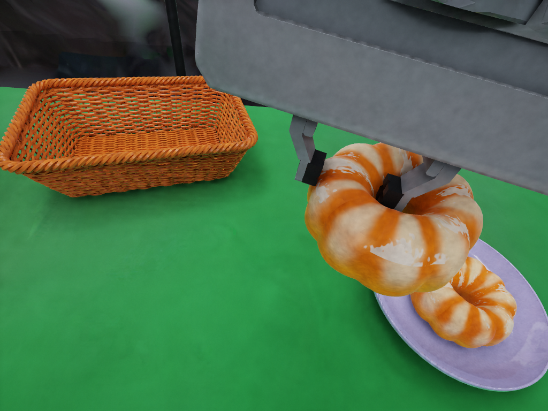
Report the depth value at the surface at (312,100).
0.131 m
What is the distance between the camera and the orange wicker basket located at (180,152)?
0.340 m
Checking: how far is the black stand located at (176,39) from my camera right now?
0.664 m
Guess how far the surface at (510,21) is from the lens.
0.093 m
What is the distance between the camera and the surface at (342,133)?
0.579 m
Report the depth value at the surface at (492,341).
0.284 m
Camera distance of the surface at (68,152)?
0.418 m
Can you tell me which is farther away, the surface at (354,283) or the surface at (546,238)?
The surface at (546,238)
